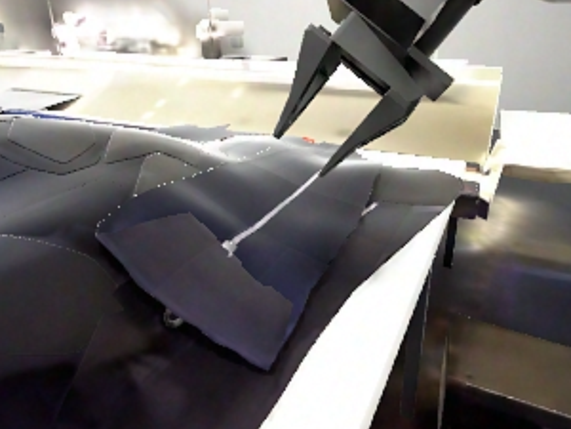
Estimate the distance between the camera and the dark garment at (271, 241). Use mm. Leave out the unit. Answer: 376
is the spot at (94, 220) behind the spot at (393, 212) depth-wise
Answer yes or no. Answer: no
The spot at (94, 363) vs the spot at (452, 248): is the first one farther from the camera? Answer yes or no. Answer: no
